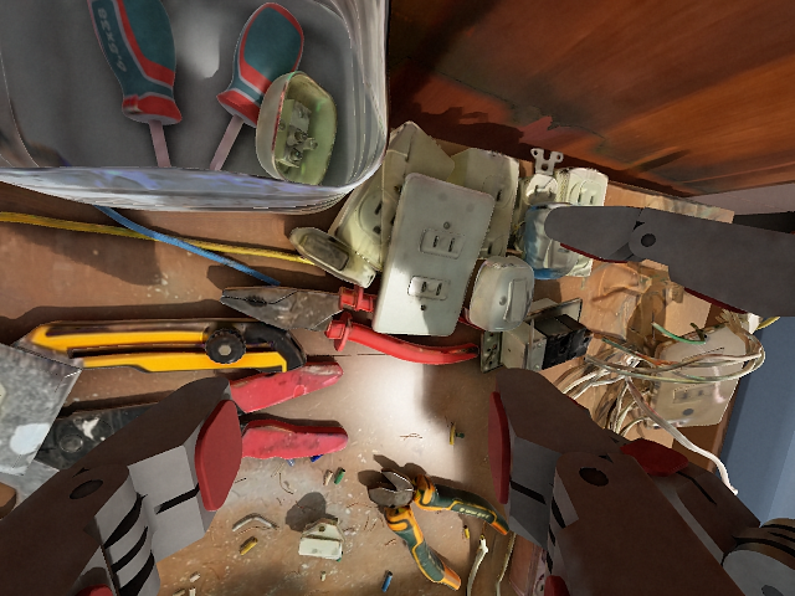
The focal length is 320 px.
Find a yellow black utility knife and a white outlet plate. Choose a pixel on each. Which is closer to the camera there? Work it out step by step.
Yellow black utility knife: at (235, 337), depth: about 20.0 cm
White outlet plate: at (404, 302), depth: about 23.3 cm
Comparison: 20.0 < 23.3
Answer: yellow black utility knife
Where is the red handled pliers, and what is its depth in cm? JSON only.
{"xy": [260, 302], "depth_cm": 20.7}
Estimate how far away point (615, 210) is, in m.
0.157
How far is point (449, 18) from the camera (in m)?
0.204
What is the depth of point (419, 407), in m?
0.286
